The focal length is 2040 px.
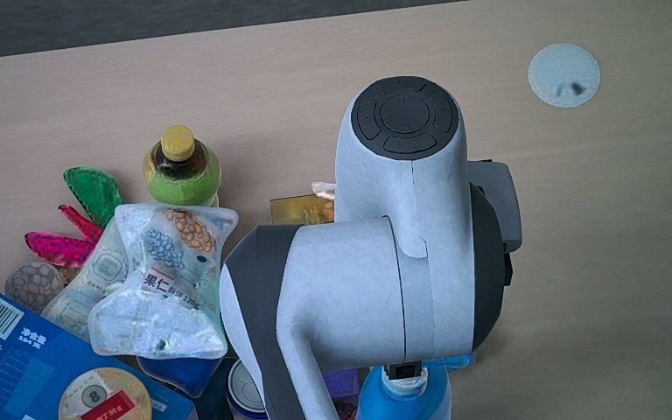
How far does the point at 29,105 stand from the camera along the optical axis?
2.011 metres

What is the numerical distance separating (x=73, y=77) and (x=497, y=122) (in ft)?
1.387

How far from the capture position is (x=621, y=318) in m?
1.918

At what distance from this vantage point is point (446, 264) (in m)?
1.287

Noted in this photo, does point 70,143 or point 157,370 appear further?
point 70,143

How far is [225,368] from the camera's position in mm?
1879

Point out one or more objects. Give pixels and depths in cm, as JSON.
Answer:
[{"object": "pale blue disc", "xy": [570, 65], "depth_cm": 202.6}]

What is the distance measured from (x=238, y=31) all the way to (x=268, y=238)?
0.773m

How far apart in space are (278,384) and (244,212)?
2.428 feet

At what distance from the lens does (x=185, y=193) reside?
1854mm

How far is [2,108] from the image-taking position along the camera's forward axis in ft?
6.594

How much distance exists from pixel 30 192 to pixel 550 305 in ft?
1.681

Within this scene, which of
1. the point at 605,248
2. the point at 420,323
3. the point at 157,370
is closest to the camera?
the point at 420,323

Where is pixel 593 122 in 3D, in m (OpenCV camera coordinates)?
(0.253, -0.086, 2.003)

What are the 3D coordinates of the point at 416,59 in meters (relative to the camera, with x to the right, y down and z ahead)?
(0.081, -0.150, 2.032)

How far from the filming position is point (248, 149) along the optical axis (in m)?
1.991

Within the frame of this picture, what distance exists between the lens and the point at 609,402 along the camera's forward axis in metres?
1.884

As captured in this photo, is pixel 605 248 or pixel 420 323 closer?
pixel 420 323
